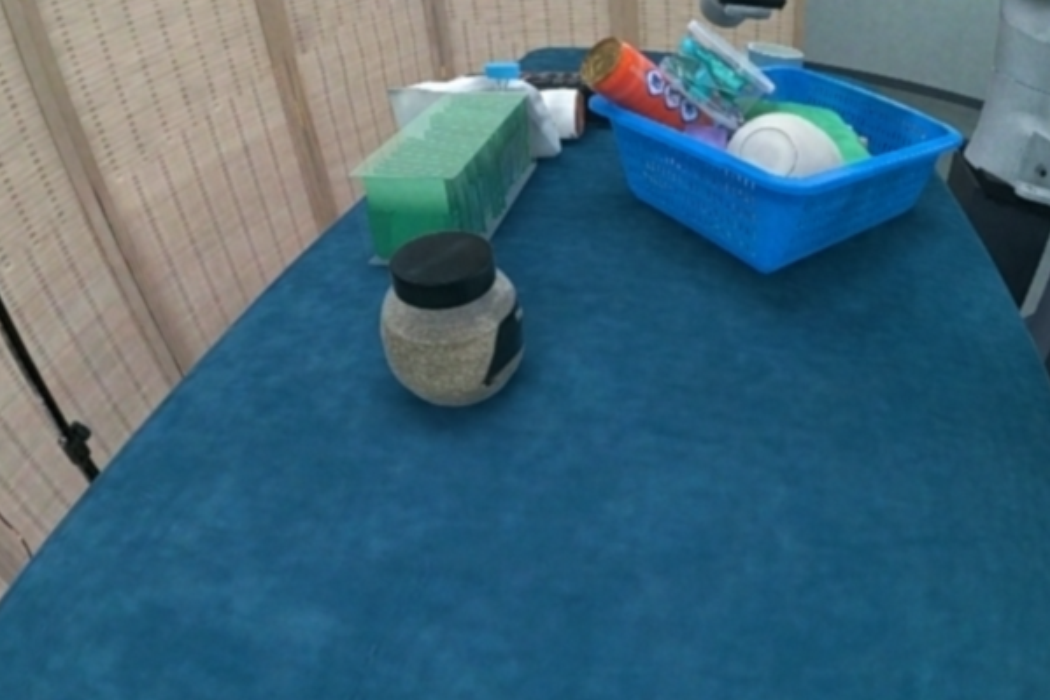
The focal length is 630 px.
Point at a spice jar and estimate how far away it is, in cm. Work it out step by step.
Location: (470, 348)
Edges: (386, 351), (523, 330)
Apparent size = sqrt((523 - 386)**2 + (351 - 330)**2) = 139 px
Real size ~ 8.9 cm
Depth = focal length * real size / apparent size = 630 * 8.9 / 139 = 40.3 cm
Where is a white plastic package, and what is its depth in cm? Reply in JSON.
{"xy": [425, 97], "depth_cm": 68.5}
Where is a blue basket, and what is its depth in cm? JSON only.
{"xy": [821, 216], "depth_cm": 44.3}
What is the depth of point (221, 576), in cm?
34.6
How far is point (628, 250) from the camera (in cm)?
53.5
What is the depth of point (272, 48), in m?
1.118
